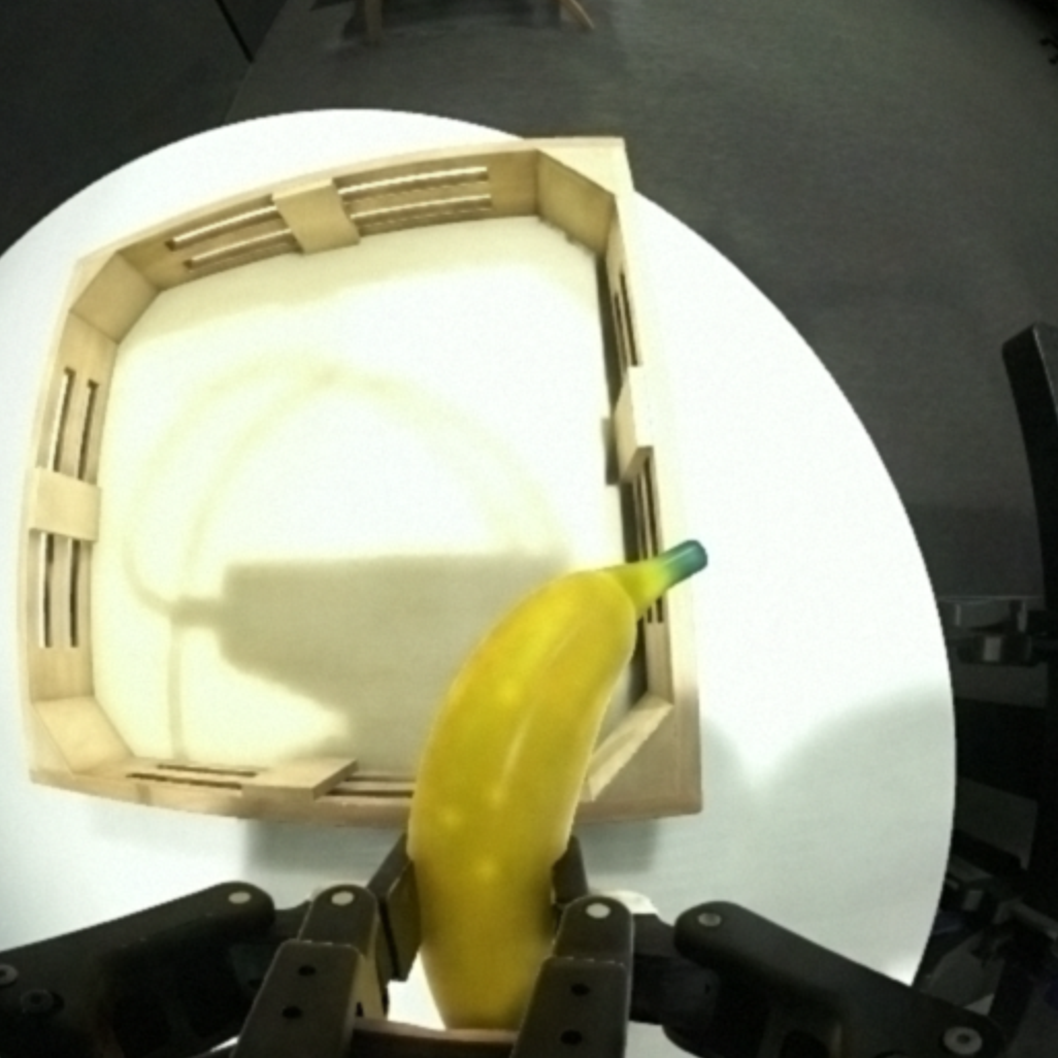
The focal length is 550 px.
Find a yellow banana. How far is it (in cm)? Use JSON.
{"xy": [473, 883], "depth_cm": 9.8}
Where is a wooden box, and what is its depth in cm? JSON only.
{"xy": [357, 498], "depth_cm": 22.9}
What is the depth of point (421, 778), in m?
0.11
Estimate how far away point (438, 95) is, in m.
1.09
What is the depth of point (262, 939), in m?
0.07
